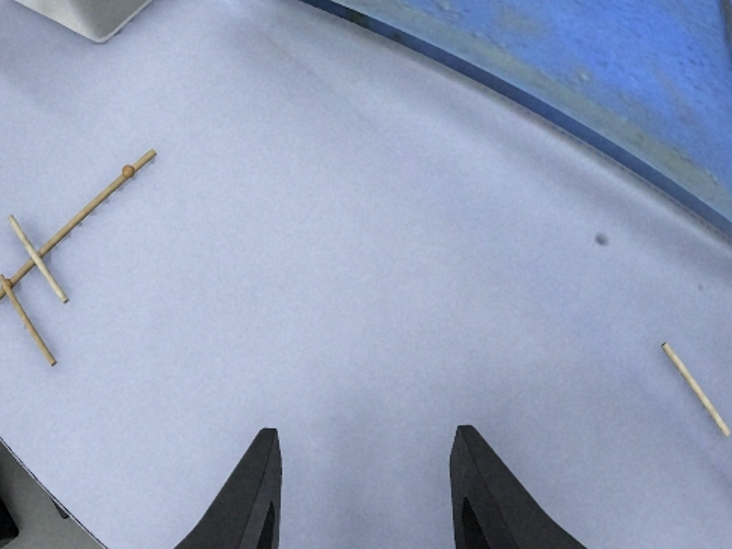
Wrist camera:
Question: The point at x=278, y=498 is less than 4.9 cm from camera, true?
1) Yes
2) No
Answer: 2

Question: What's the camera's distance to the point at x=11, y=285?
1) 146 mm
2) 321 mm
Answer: 1

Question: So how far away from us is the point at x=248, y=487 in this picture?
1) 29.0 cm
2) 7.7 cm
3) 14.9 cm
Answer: 2

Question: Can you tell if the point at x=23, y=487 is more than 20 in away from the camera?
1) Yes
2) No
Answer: 1

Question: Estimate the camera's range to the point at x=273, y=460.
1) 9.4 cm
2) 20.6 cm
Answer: 1

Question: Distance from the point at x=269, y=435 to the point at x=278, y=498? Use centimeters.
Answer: 1.6 cm

